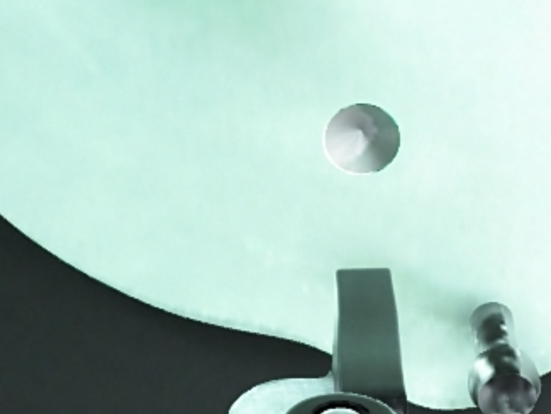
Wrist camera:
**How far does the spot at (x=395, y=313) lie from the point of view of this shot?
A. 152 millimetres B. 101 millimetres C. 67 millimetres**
A

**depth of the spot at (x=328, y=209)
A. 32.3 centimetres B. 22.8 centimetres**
B

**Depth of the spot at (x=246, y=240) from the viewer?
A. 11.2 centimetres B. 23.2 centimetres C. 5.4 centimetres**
B

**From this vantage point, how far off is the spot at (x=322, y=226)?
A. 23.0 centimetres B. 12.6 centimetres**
A

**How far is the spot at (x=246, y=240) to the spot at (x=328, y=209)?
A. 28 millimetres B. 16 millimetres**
B

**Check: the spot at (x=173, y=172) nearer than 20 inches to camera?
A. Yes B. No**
A

